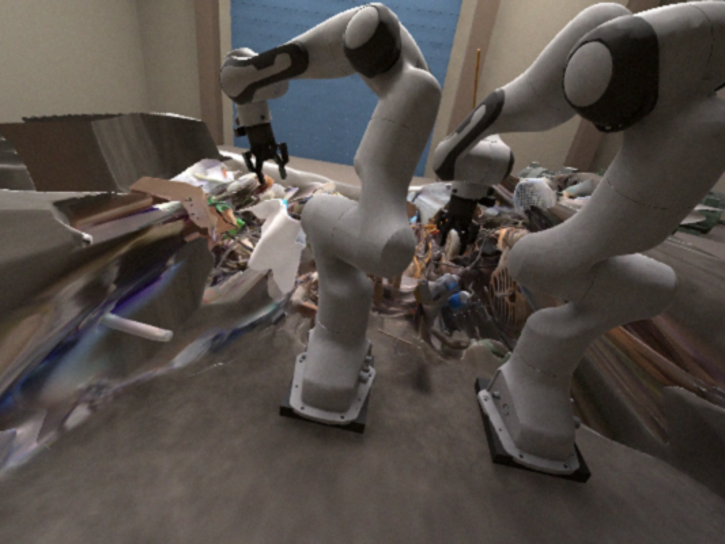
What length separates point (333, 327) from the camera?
0.66 meters

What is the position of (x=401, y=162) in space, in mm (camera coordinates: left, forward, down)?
(-64, 566, -184)

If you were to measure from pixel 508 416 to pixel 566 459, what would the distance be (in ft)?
0.38

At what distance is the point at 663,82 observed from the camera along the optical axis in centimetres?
37.3

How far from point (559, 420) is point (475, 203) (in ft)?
1.78

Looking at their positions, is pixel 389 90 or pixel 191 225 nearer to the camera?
pixel 389 90

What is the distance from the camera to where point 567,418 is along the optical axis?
639 mm

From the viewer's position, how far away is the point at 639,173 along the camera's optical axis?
42.3cm

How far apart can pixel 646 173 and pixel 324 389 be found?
586mm

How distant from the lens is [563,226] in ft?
1.85

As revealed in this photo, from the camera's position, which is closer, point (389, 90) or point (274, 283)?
point (389, 90)

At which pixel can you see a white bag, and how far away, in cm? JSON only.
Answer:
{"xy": [276, 235], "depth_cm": 83.0}

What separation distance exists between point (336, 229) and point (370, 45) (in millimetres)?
301

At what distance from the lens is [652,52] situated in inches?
14.17

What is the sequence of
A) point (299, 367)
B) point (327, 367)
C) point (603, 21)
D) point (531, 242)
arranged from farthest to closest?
point (299, 367) > point (327, 367) > point (531, 242) > point (603, 21)

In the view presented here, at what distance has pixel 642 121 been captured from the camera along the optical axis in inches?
16.02

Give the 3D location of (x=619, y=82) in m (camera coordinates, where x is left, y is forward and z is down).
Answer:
(-0.280, 0.375, -0.207)

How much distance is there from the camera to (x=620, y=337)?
2.724 ft
